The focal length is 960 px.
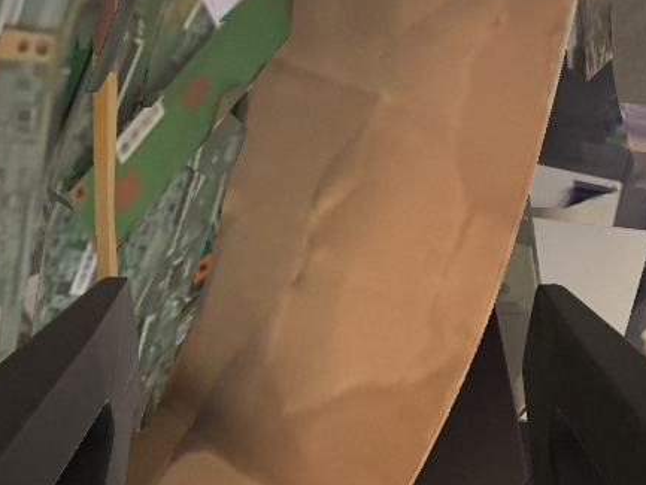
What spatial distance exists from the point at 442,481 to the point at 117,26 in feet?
2.228

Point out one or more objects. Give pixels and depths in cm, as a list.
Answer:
- yellow stick (109, 129): 34.6 cm
- long thin green board (227, 135): 40.6 cm

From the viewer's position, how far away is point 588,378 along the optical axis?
9.2 centimetres

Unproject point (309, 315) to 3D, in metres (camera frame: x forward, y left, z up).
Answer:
(0.448, 0.006, -0.034)

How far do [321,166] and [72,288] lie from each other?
11.9 centimetres

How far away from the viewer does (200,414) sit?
0.472m

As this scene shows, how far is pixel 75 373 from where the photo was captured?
90mm

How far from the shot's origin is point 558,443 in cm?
10.6

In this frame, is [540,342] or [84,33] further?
[84,33]

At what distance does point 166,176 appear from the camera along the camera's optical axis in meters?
0.388

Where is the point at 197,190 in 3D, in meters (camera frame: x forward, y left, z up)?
(0.405, 0.053, 0.022)

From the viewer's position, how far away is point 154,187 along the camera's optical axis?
38.5 centimetres

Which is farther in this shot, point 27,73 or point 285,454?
point 285,454

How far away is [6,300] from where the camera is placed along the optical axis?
14.31 inches

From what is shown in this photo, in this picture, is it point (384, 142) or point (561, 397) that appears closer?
point (561, 397)

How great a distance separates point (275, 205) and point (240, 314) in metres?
0.058

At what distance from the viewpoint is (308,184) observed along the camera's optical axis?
42.9cm

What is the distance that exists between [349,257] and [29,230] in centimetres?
14.4
